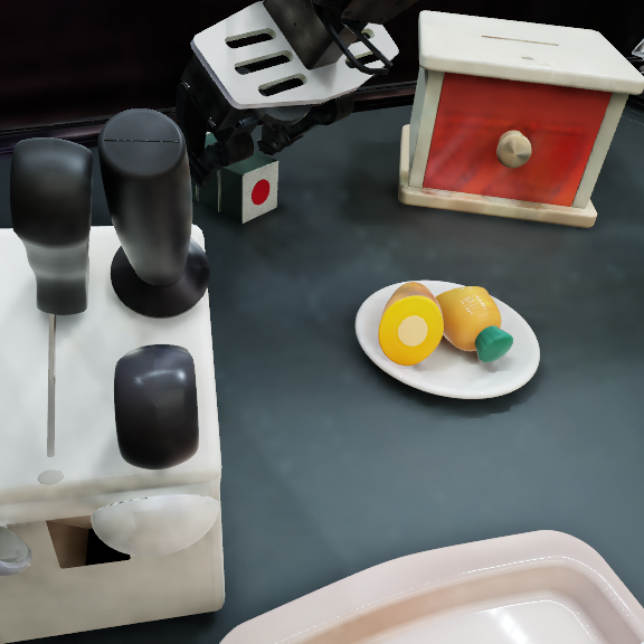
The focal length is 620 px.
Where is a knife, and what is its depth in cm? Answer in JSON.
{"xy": [60, 178], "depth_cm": 9.6}
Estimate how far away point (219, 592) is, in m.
0.207
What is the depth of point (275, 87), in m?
0.356
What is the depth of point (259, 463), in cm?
27.2
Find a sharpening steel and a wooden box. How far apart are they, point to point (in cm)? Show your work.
Sharpening steel: pixel (158, 158), depth ≈ 10.1 cm
Wooden box: pixel (540, 129), depth ≈ 44.4 cm
Difference in the image plane ≈ 21.5 cm
Depth difference = 44.4 − 10.1 = 34.3 cm
Straight-line distance = √(difference in the image plane² + depth difference²) = √(21.5² + 34.3²) = 40.5 cm
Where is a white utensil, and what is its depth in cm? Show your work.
Pixel: (119, 530)
Edge pixels: (95, 532), (215, 520)
Size in the image = √((215 − 95)² + (532 − 520)²) = 121 px
Actual size ≈ 2.7 cm
Distance from the camera = focal length × actual size / size in the image = 620 × 2.7 / 121 = 13.8 cm
